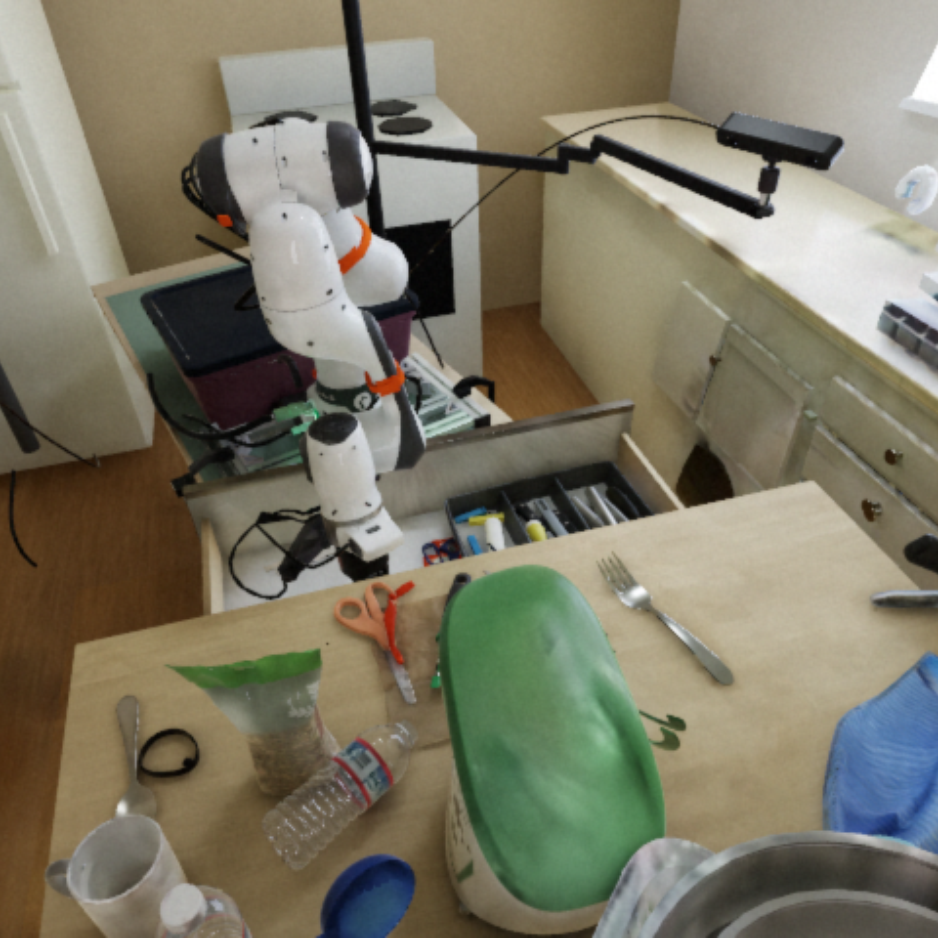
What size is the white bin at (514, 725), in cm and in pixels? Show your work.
True span ≈ 30.0 cm
Opposite edges: (557, 572), (571, 931)
Apparent span = √((571 − 557)² + (931 − 572)²) = 359 px
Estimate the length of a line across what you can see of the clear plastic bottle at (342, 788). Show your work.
True span ≈ 5.7 cm
Opposite edges: (324, 768), (363, 811)
Apparent span = √((363 − 324)² + (811 − 768)²) = 58 px
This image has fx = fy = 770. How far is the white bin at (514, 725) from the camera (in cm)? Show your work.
Depth = focal length × true span ÷ apparent span = 770 × 30.0 ÷ 359 = 64.3 cm
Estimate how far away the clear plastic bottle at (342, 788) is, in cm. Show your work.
Depth = focal length × true span ÷ apparent span = 770 × 5.7 ÷ 58 = 75.7 cm
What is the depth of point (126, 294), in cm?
211.7
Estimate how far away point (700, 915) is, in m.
0.390
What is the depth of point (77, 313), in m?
2.382
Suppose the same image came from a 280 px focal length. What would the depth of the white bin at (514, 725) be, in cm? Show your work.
Depth = focal length × true span ÷ apparent span = 280 × 30.0 ÷ 359 = 23.4 cm
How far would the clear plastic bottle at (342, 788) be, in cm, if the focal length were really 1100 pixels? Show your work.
Depth = focal length × true span ÷ apparent span = 1100 × 5.7 ÷ 58 = 108.1 cm
